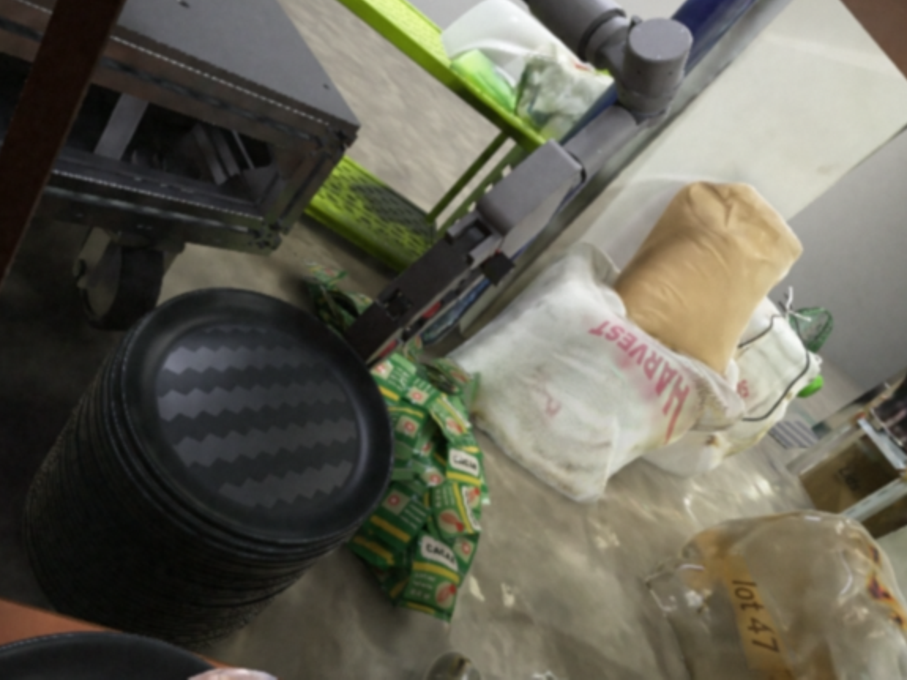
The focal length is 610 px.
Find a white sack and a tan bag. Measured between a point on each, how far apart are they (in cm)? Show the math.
White sack: pixel (533, 398), depth: about 106.2 cm
Tan bag: pixel (685, 291), depth: about 101.8 cm
Difference in the image plane: about 30.8 cm
Depth difference = 106.2 - 101.8 = 4.4 cm
Straight-line distance = sqrt(difference in the image plane^2 + depth difference^2) = sqrt(30.8^2 + 4.4^2) = 31.1 cm
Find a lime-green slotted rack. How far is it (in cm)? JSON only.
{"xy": [426, 54], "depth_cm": 101.2}
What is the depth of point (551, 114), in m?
1.13
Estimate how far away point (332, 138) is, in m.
0.59
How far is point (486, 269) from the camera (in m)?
0.68
